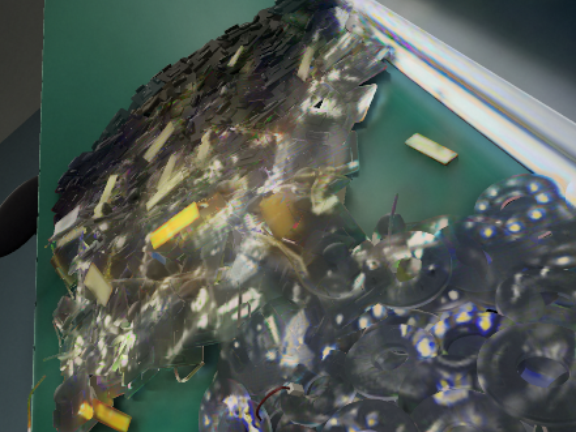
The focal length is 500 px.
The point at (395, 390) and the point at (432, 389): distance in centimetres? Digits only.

1.4

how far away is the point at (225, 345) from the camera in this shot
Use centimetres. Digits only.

27.7

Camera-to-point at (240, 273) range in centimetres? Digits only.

29.7

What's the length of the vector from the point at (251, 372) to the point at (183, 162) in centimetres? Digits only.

22.8

